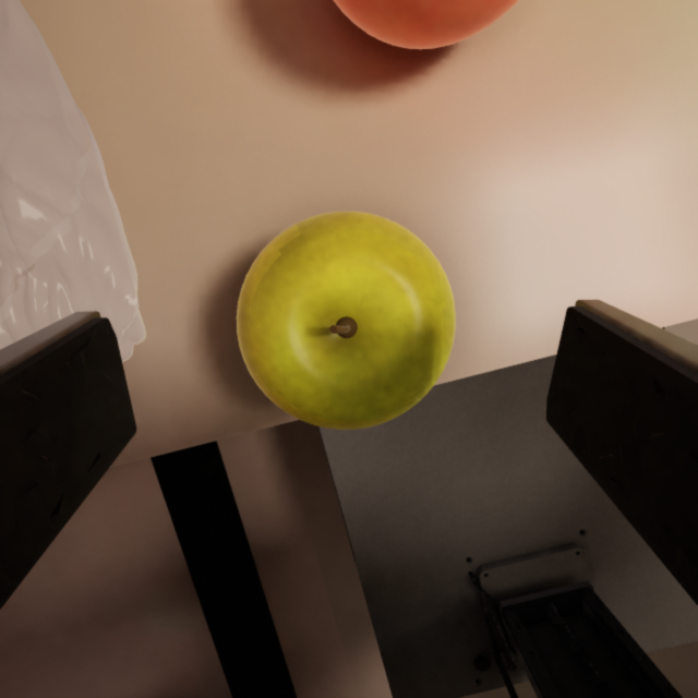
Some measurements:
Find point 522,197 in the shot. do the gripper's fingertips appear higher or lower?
lower
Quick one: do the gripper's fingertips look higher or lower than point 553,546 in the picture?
higher
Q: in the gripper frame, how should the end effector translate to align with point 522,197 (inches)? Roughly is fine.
right 3 inches, then up 1 inch
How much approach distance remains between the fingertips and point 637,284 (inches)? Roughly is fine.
around 3 inches
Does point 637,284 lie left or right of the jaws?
right
